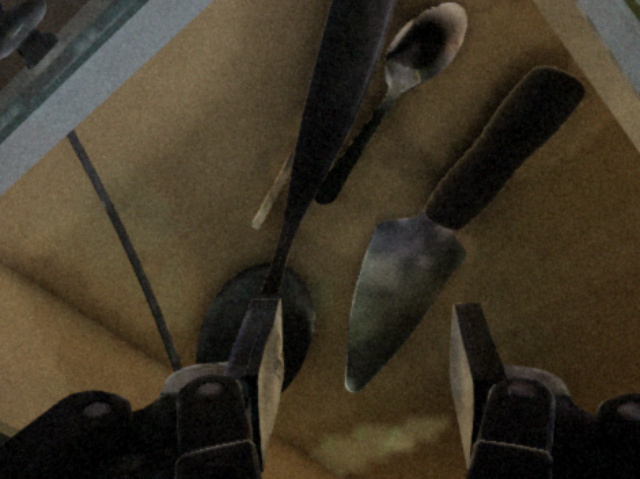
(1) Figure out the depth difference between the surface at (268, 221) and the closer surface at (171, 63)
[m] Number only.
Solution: 0.062
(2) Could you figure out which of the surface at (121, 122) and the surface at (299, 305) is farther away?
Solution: surface at (299, 305)
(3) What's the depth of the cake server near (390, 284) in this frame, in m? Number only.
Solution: 0.413
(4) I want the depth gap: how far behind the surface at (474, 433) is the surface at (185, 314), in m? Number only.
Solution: 0.325
